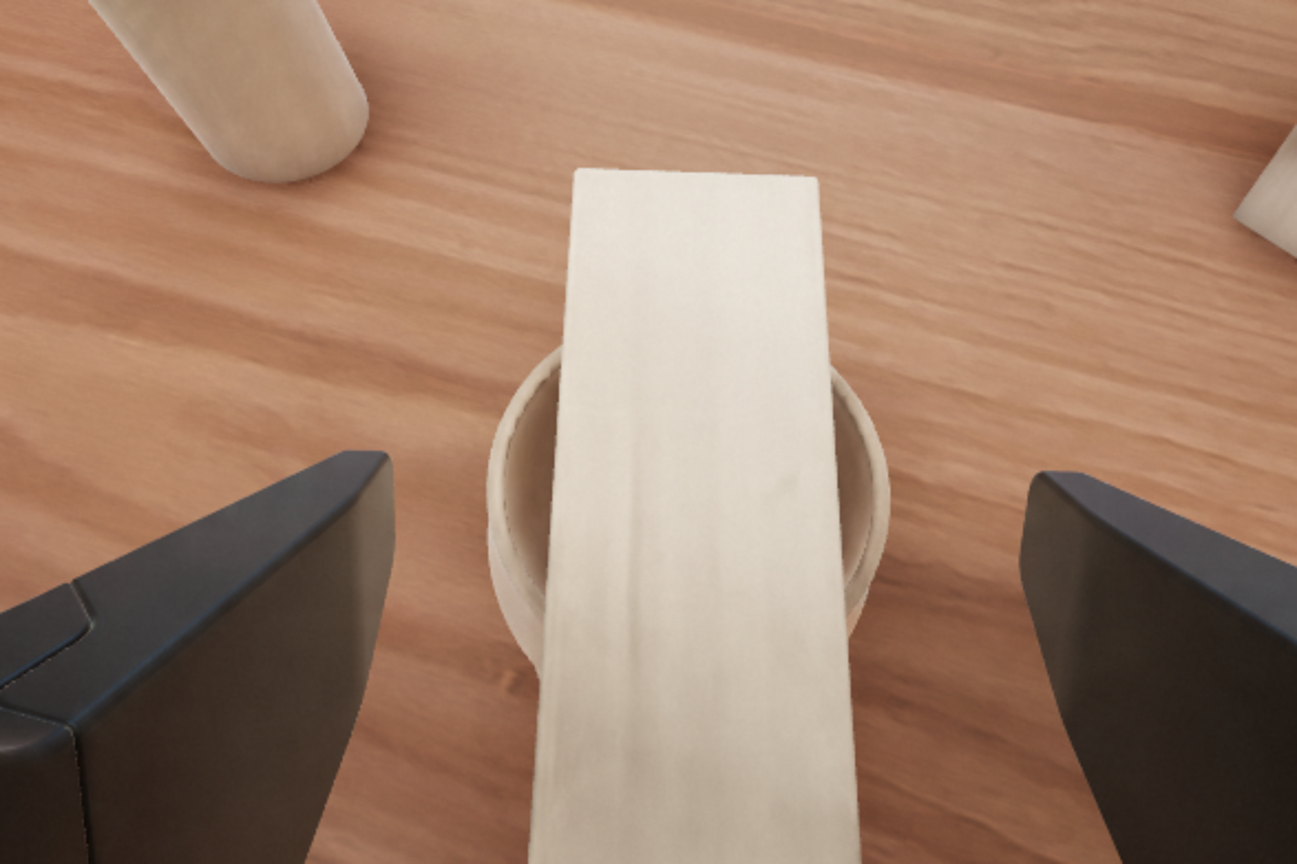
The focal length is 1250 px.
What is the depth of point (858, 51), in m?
0.26
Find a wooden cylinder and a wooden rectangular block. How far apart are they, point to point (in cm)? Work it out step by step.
Wooden cylinder: at (268, 54), depth ≈ 20.3 cm
Wooden rectangular block: at (692, 511), depth ≈ 12.6 cm
Difference in the image plane ≈ 8.9 cm
Depth difference = 20.3 - 12.6 = 7.7 cm
Straight-line distance = √(difference in the image plane² + depth difference²) = √(8.9² + 7.7²) = 11.8 cm
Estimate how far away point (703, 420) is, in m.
0.13
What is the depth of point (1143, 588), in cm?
8.8
